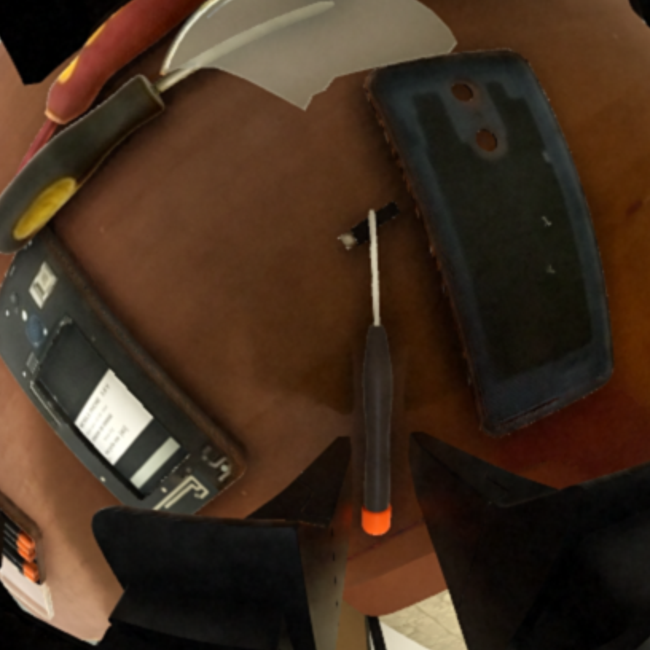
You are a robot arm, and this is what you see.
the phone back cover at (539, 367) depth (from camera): 11.3 cm
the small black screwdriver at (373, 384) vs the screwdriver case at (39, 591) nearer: The small black screwdriver
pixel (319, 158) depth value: 10.6 cm
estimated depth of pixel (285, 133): 10.5 cm
